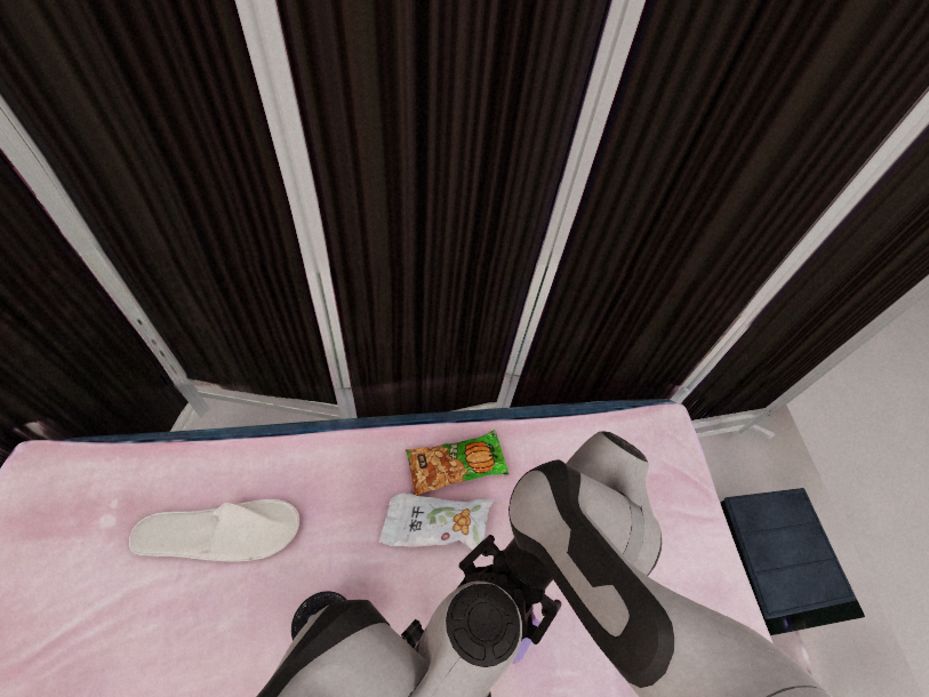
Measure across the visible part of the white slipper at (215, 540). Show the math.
Actual span ~ 9.6 cm
Edges: (212, 508), (217, 560)
Span in the image = sqrt((217 - 212)**2 + (560 - 508)**2) = 52 px
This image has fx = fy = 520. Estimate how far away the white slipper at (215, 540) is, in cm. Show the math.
Distance = focal length * actual span / span in the image = 520 * 9.6 / 52 = 96.0 cm
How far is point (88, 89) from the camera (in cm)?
82.3
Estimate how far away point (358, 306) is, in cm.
120.5
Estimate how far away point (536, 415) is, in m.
1.187
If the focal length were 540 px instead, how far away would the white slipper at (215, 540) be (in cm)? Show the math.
Distance = focal length * actual span / span in the image = 540 * 9.6 / 52 = 99.7 cm
